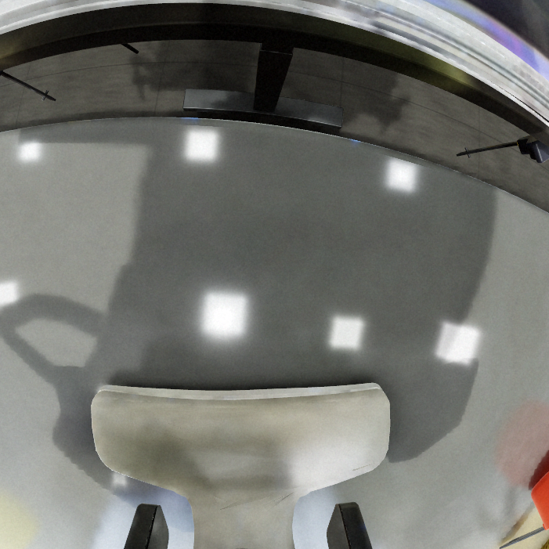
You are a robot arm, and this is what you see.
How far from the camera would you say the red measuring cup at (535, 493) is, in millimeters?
Estimated at 109 millimeters.

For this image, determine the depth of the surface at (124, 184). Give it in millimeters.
74 millimeters.

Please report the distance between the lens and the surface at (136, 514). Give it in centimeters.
Roughly 6.3 centimeters.

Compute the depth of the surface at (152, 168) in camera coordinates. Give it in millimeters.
The camera is 74 millimeters from the surface at (152, 168).

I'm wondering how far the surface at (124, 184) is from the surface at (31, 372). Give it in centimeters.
About 7.3 centimeters.

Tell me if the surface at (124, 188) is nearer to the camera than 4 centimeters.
Nope

